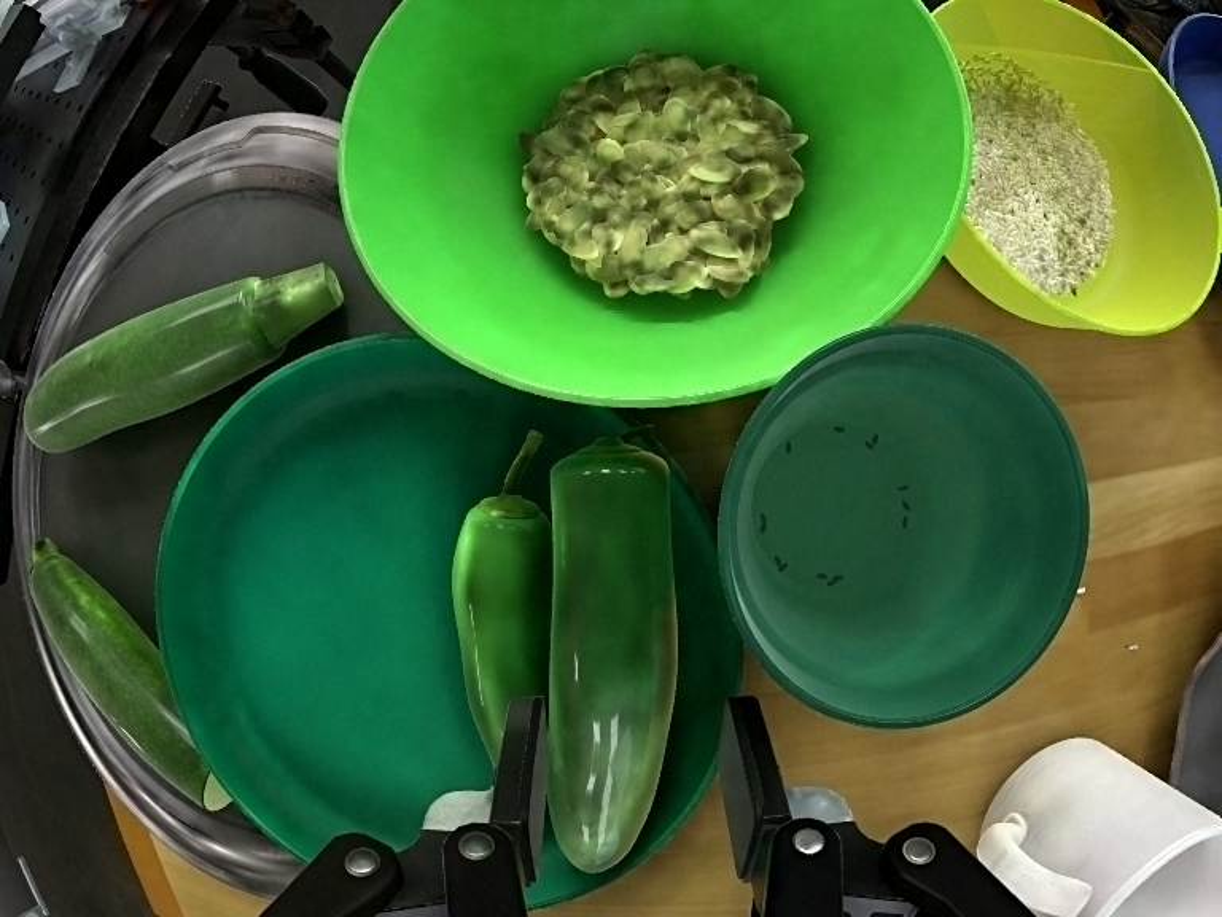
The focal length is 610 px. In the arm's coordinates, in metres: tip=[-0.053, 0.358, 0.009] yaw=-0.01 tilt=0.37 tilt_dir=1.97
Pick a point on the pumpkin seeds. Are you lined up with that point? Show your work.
Pumpkin seeds: pixel (697, 226)
Where the gripper would land: (637, 715)
Gap right in the image: about 0.015 m
Gap up in the image: about 0.129 m
Image right, in the arm's axes = (cos(yaw), sin(yaw)) = (cos(-0.01), sin(-0.01)) = (1.000, -0.010)
Image up, in the arm's axes = (-sin(yaw), cos(yaw)) = (0.010, 1.000)
Move = gap right * image right + gap up * image up = 0.015 * (1.000, -0.010) + 0.129 * (0.010, 1.000) = (0.016, 0.129) m
Goal = tip + move = (-0.053, 0.358) + (0.016, 0.129) = (-0.037, 0.487) m
Length of the move = sqrt(0.016^2 + 0.129^2) = 0.130 m
Lined up (within 0.02 m)? 0.130 >= 0.02, so no
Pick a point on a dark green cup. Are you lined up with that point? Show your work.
Dark green cup: pixel (934, 467)
Where the gripper would land: (637, 715)
Gap right in the image: about 0.080 m
Gap up in the image: about 0.058 m
Image right, in the arm's axes = (cos(yaw), sin(yaw)) = (cos(-0.01), sin(-0.01)) = (1.000, -0.010)
Image up, in the arm's axes = (-sin(yaw), cos(yaw)) = (0.010, 1.000)
Move = gap right * image right + gap up * image up = 0.080 * (1.000, -0.010) + 0.058 * (0.010, 1.000) = (0.081, 0.057) m
Goal = tip + move = (-0.053, 0.358) + (0.081, 0.057) = (0.028, 0.415) m
Length of the move = sqrt(0.081^2 + 0.057^2) = 0.099 m
Lined up (within 0.02 m)? 0.099 >= 0.02, so no
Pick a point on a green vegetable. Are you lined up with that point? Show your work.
Green vegetable: pixel (613, 653)
Where the gripper would land: (637, 715)
Gap right in the image: about -0.004 m
Gap up in the image: about 0.017 m
Image right, in the arm's axes = (cos(yaw), sin(yaw)) = (cos(-0.01), sin(-0.01)) = (1.000, -0.010)
Image up, in the arm's axes = (-sin(yaw), cos(yaw)) = (0.010, 1.000)
Move = gap right * image right + gap up * image up = -0.004 * (1.000, -0.010) + 0.017 * (0.010, 1.000) = (-0.004, 0.017) m
Goal = tip + move = (-0.053, 0.358) + (-0.004, 0.017) = (-0.057, 0.375) m
Length of the move = sqrt((-0.004)^2 + 0.017^2) = 0.017 m
Lined up (within 0.02 m)? 0.017 < 0.02, so yes
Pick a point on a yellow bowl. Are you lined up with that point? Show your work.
Yellow bowl: pixel (1149, 124)
Where the gripper would land: (637, 715)
Gap right in the image: about 0.184 m
Gap up in the image: about 0.178 m
Image right, in the arm's axes = (cos(yaw), sin(yaw)) = (cos(-0.01), sin(-0.01)) = (1.000, -0.010)
Image up, in the arm's axes = (-sin(yaw), cos(yaw)) = (0.010, 1.000)
Move = gap right * image right + gap up * image up = 0.184 * (1.000, -0.010) + 0.178 * (0.010, 1.000) = (0.186, 0.176) m
Goal = tip + move = (-0.053, 0.358) + (0.186, 0.176) = (0.133, 0.534) m
Length of the move = sqrt(0.186^2 + 0.176^2) = 0.256 m
Lined up (within 0.02 m)? 0.256 >= 0.02, so no
